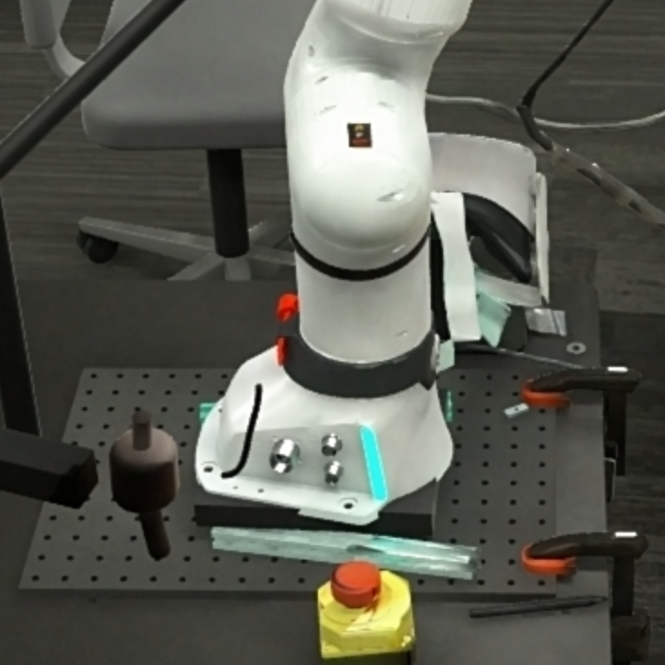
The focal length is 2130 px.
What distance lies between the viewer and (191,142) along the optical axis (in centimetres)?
302.4

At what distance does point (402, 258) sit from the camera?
65.90 inches

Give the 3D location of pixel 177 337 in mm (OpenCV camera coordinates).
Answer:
(-153, 4, 2109)

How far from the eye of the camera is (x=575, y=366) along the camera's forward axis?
2.004 m

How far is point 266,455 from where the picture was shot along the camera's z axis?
5.950ft

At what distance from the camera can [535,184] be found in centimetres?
193.0

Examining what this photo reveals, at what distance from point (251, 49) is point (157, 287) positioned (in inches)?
40.34

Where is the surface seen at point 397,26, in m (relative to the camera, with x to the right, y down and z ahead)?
(0.047, -0.226, 1.558)

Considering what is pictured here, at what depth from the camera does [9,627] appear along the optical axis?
179.7 cm

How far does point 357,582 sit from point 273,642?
0.129m

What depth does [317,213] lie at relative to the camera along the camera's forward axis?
1.579 m

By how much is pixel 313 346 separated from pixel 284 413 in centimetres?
6.8

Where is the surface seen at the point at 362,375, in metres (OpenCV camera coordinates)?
(0.025, 0.035, 1.744)

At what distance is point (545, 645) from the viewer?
174.3 centimetres

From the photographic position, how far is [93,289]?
2181mm

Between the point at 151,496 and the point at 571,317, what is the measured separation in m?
0.898
